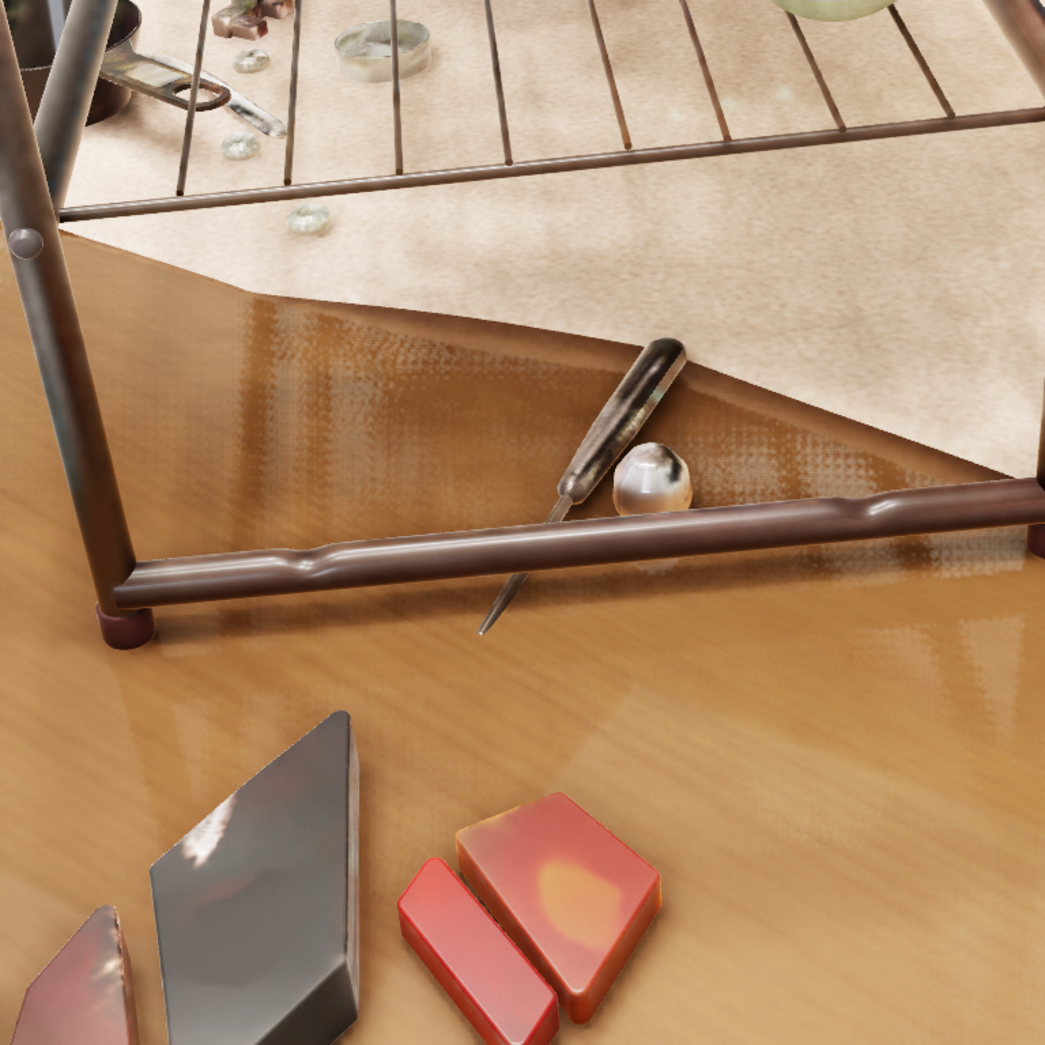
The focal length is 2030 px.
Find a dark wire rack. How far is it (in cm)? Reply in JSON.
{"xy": [189, 580], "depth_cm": 60.8}
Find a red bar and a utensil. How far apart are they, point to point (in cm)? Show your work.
Red bar: pixel (479, 955), depth ≈ 49.6 cm
Utensil: pixel (584, 466), depth ≈ 66.3 cm
Difference in the image plane ≈ 12.8 cm
Depth difference = 66.3 - 49.6 = 16.7 cm
Total distance = √(difference in the image plane² + depth difference²) = √(12.8² + 16.7²) = 21.0 cm
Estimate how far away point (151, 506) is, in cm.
68.2
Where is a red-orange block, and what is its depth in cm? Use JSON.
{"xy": [578, 932], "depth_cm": 50.0}
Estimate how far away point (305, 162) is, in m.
0.873
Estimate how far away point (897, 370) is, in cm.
70.2
